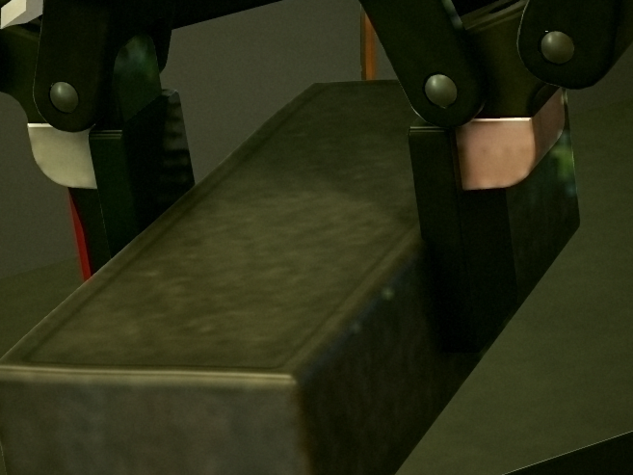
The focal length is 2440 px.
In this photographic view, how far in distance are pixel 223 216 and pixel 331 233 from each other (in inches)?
0.88

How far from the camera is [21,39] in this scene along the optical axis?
1.275 feet

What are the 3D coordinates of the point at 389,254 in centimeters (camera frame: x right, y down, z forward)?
(1.1, 0.3, 36.8)

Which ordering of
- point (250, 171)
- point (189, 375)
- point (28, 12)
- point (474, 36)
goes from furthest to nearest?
point (250, 171)
point (28, 12)
point (474, 36)
point (189, 375)

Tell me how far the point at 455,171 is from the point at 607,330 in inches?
79.79

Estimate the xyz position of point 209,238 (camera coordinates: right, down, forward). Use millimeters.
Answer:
(-17, 0, 386)

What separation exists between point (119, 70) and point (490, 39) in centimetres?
6.4

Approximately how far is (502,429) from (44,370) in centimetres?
187.8

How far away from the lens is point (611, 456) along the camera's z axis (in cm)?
57.0

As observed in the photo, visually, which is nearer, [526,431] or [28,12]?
[28,12]

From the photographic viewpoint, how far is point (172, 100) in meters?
0.401

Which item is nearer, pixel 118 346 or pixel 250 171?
pixel 118 346

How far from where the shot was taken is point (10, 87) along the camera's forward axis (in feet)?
1.289

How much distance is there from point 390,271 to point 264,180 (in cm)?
5.3

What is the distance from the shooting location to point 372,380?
35.2 cm

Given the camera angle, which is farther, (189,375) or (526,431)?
(526,431)

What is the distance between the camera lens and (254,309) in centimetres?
35.6

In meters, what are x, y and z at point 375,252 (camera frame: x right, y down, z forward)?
(0.009, 0.002, 0.370)

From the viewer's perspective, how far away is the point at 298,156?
41.6cm

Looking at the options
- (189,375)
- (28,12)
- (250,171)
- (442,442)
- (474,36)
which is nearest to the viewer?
(189,375)

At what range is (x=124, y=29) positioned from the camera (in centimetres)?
38.1

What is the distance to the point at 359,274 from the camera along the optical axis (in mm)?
362

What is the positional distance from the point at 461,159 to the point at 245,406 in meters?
0.058
